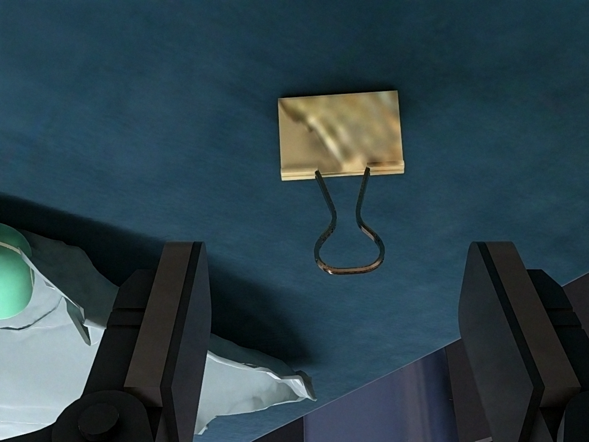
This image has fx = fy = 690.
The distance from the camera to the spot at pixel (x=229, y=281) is 27.7 cm.
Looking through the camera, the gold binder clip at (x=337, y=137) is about 18.0 cm away.
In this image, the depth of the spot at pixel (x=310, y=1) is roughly 15.9 cm.
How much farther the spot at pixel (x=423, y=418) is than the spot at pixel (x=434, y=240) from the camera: 35.5 cm.
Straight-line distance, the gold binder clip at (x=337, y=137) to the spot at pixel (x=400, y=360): 20.3 cm.
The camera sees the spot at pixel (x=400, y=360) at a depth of 35.5 cm.
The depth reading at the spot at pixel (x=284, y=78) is 18.0 cm.
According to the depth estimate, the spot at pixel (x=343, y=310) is 30.2 cm from the camera.
